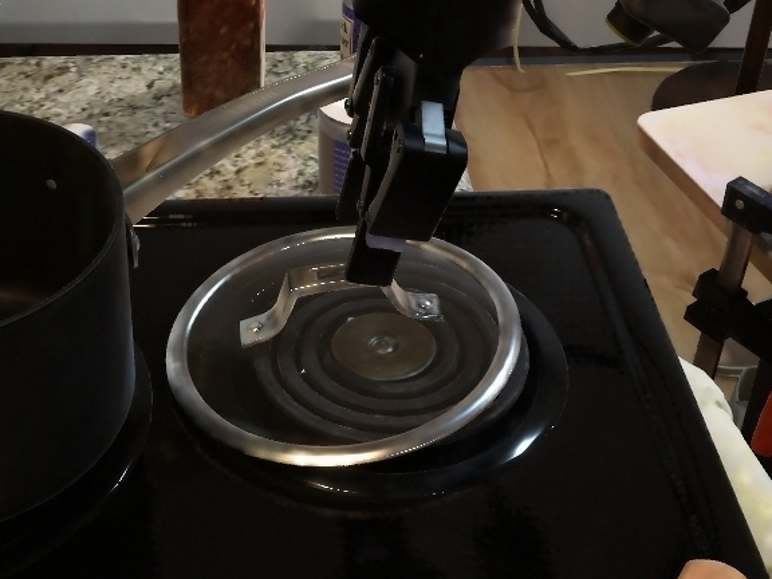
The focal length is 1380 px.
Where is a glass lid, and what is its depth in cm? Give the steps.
Position in the image: (386, 374)
Opposite edges: (167, 346), (519, 346)
Span in the image = 519 - 167 = 352 px
Actual span ~ 17.6 cm
Distance = focal length * actual span / span in the image = 1380 * 17.6 / 352 = 69.0 cm
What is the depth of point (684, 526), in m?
0.62
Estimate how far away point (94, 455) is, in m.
0.61
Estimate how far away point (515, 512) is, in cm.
62.6
